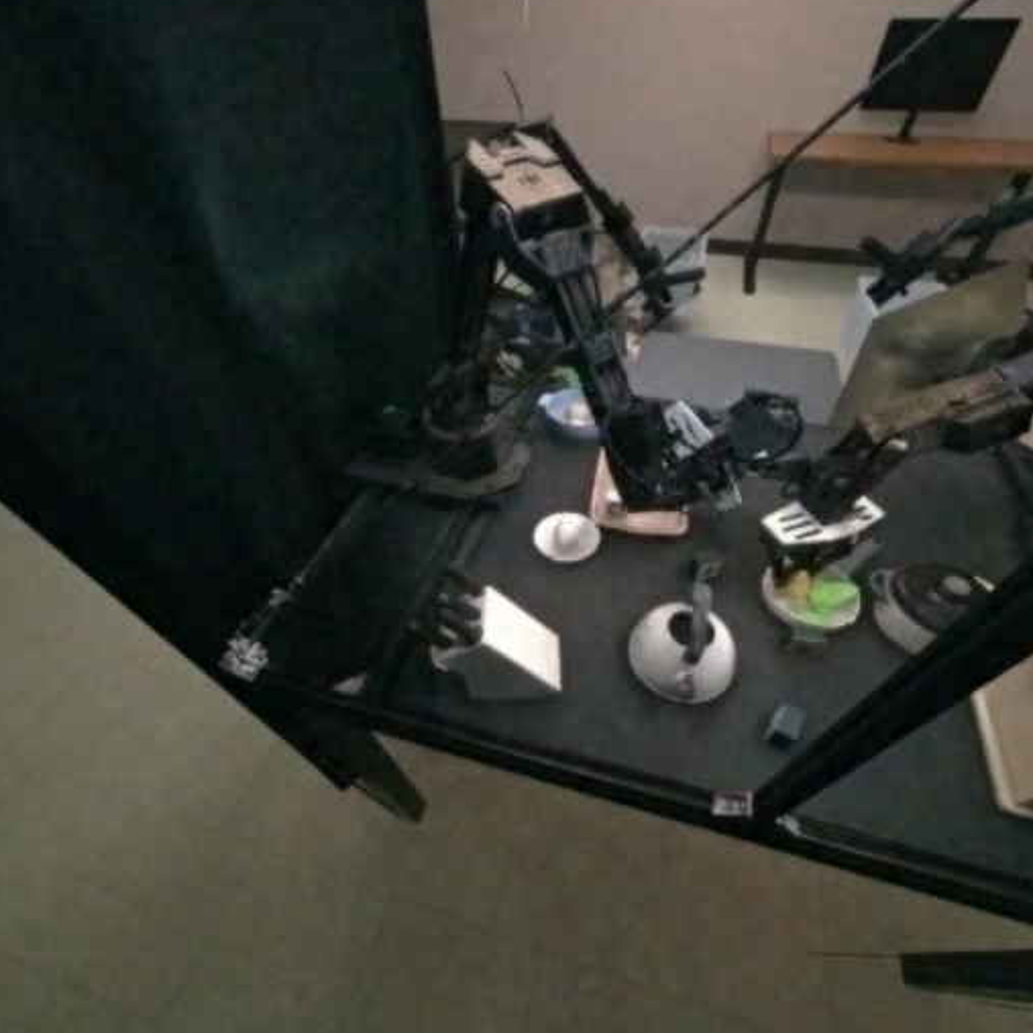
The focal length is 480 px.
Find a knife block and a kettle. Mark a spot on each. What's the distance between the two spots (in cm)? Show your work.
Knife block: pixel (522, 644), depth ≈ 51.0 cm
Kettle: pixel (697, 638), depth ≈ 48.1 cm
Gap across the image ≈ 17.9 cm
Depth gap = 51.0 - 48.1 = 2.9 cm
Total distance = √(gap across the image² + depth gap²) = √(17.9² + 2.9²) = 18.1 cm
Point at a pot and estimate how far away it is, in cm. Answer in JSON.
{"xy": [901, 628], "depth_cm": 57.7}
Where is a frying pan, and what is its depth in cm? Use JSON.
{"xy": [852, 608], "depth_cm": 61.6}
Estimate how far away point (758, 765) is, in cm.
51.1
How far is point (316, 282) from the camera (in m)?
0.682
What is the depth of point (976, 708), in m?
0.543
